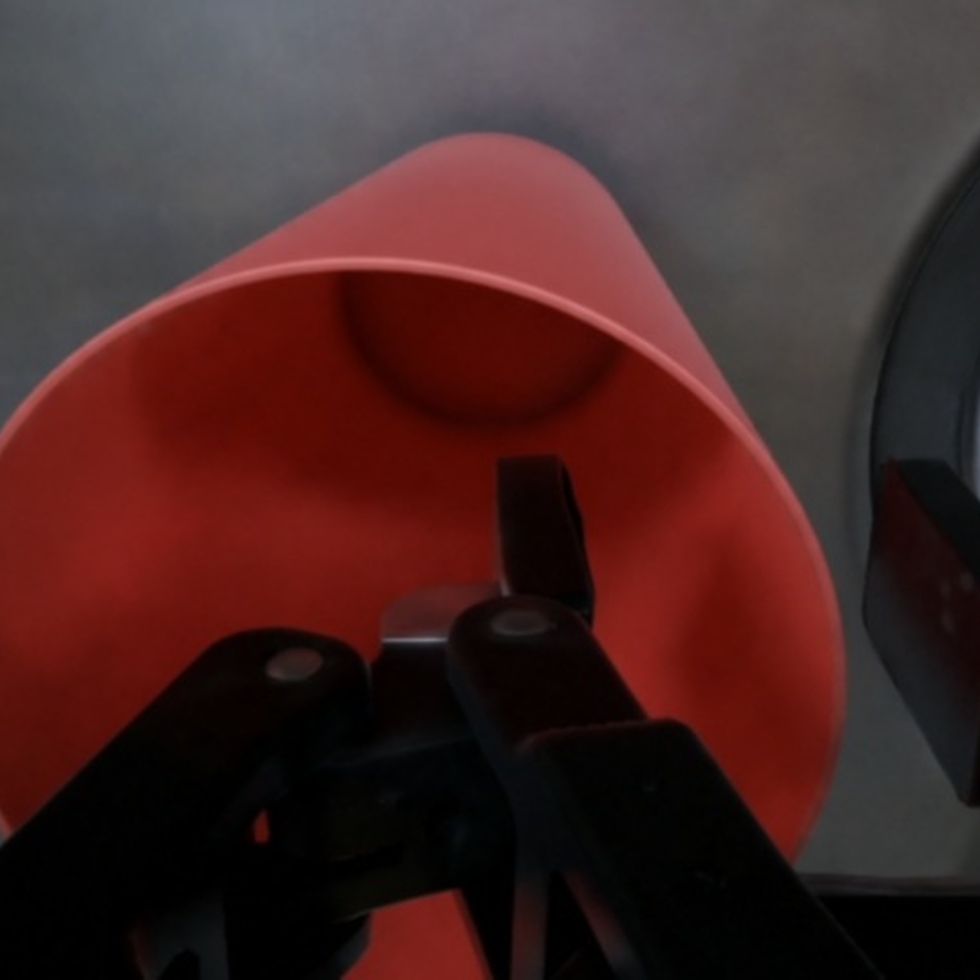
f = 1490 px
In the wrist camera image, pointing straight at the spot at (31, 17) requires the gripper to move up.
In the tool frame, the up-or-down offset from the tool line to the spot at (76, 94) is 2.8 cm up.
In this image, the spot at (76, 94) sits on the gripper's left.
